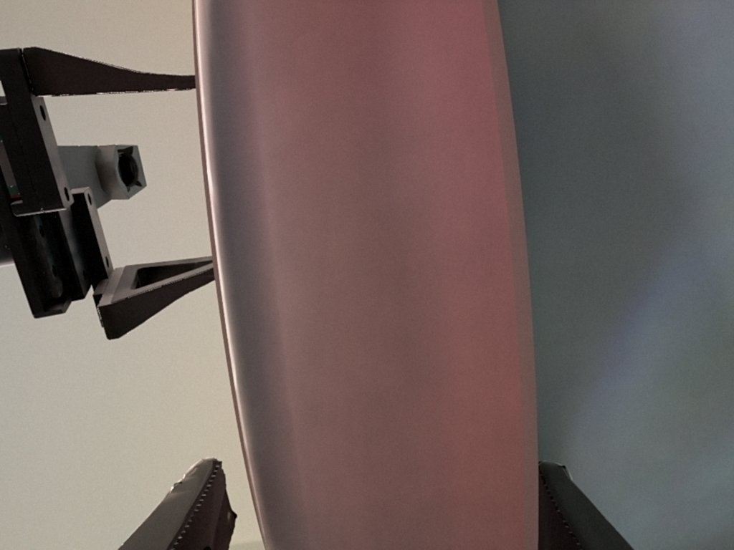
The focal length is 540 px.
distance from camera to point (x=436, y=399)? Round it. Relative to the camera, point (x=436, y=399) sits at a depth of 5 cm.
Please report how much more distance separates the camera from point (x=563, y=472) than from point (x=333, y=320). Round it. Along the optical axis, point (x=563, y=472) is offset behind point (x=333, y=320) by 4 cm.
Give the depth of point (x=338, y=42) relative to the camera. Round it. Point (x=338, y=42) has a depth from the camera of 5 cm.
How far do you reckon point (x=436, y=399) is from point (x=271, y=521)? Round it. The real-world distance between point (x=436, y=399) and point (x=271, y=521) is approximately 4 cm.
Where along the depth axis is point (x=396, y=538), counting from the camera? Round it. Point (x=396, y=538) is at a depth of 6 cm.
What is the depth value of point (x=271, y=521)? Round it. The distance from the camera to point (x=271, y=521) is 7 cm.
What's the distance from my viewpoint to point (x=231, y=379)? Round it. The distance from the camera to point (x=231, y=379) is 8 cm.
